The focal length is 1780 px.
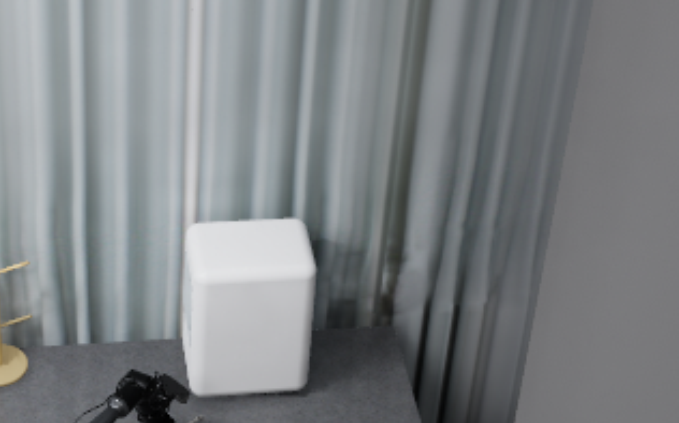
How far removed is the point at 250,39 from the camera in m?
4.152

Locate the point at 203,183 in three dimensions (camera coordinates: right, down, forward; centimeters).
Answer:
(-33.6, -6.9, 439.0)

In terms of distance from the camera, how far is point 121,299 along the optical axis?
4576mm

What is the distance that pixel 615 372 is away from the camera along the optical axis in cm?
520.4

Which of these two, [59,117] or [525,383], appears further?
[525,383]

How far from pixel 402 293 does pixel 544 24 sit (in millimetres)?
871

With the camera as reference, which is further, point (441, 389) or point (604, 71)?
point (441, 389)

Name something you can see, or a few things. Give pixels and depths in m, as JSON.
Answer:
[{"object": "white box", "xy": [226, 282], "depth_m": 4.237}]

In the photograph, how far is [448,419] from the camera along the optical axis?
16.599 ft

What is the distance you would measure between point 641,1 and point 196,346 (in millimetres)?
1388

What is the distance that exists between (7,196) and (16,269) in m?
0.231

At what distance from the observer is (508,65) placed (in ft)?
14.188

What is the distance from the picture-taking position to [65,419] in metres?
4.393

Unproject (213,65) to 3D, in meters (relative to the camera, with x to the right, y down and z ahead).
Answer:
(-0.295, -0.343, 4.180)

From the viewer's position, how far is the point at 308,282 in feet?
14.046

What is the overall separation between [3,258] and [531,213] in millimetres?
1355

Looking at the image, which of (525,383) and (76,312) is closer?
(76,312)

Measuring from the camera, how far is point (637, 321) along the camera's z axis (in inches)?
200.27
